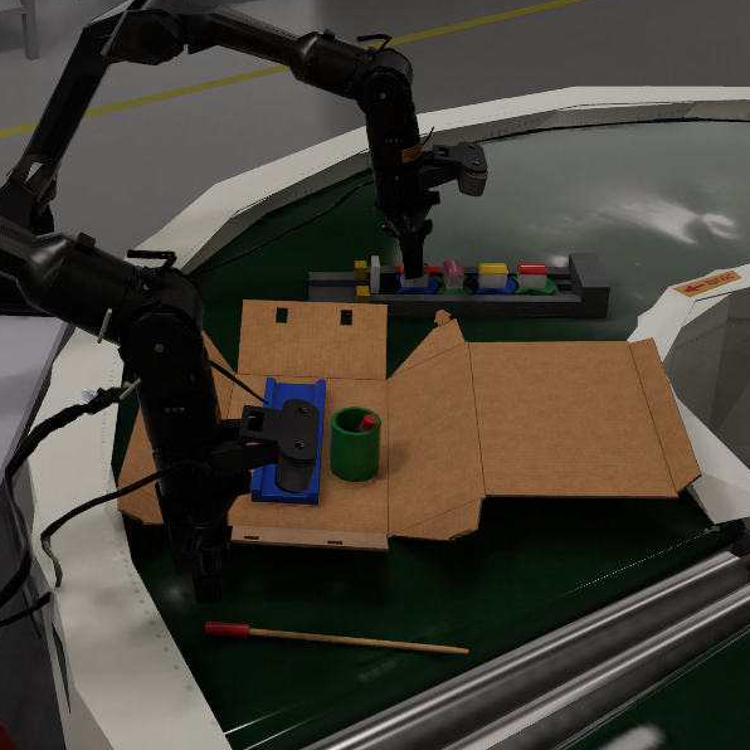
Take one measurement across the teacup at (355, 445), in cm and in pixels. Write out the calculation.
Physical span ≈ 7.1 cm
Edges: (355, 406), (355, 481)
Span in pixels = 481 − 406 = 75 px
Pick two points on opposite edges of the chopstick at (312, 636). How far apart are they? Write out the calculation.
Physical span ≈ 20.9 cm
Edges: (205, 627), (467, 651)
Span in pixels = √((467 − 205)² + (651 − 627)²) = 263 px
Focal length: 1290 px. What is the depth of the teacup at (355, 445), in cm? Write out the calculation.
Distance from the camera = focal length × physical span / span in pixels = 1290 × 7.1 / 75 = 122.1 cm
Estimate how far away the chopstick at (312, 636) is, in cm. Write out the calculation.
Distance from the camera = focal length × physical span / span in pixels = 1290 × 20.9 / 263 = 102.5 cm
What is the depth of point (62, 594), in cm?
104.4
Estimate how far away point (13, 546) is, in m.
1.595
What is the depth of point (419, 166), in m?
1.427
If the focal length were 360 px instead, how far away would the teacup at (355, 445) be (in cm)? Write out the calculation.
Distance from the camera = focal length × physical span / span in pixels = 360 × 7.1 / 75 = 34.1 cm
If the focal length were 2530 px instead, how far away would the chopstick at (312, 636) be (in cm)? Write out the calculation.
Distance from the camera = focal length × physical span / span in pixels = 2530 × 20.9 / 263 = 201.1 cm
